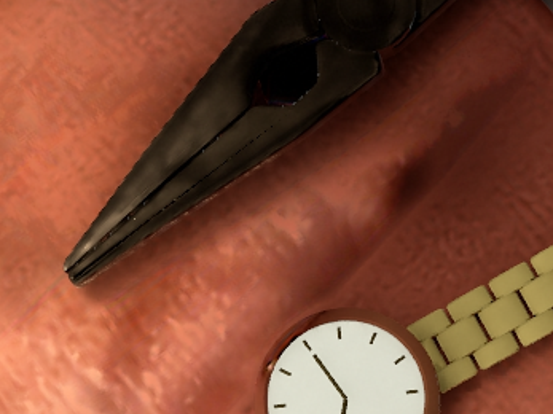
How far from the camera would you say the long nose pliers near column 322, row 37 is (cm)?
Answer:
Maybe 61.2cm.
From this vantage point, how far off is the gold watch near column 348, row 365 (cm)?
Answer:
Its depth is about 60.1cm.
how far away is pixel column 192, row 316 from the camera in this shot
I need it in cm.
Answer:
Looks like 61.2cm.
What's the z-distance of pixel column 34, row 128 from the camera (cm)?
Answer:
Roughly 61.9cm from the viewpoint.
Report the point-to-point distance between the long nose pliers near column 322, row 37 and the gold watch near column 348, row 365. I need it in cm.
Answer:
~5.0cm
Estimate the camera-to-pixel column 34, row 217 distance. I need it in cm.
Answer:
Maybe 61.6cm.
